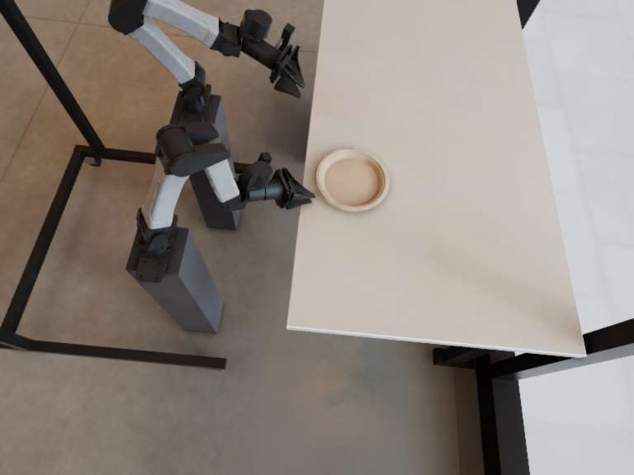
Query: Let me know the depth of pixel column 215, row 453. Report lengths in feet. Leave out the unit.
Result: 5.2
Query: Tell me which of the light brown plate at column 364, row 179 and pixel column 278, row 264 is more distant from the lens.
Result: pixel column 278, row 264
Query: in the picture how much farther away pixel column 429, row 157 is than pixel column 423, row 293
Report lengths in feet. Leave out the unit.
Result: 0.7
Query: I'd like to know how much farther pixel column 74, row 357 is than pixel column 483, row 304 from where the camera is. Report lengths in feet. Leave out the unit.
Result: 1.8
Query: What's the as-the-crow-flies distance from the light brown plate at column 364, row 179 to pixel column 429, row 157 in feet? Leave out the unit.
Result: 0.8
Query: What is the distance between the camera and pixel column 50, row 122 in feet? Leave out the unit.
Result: 7.1
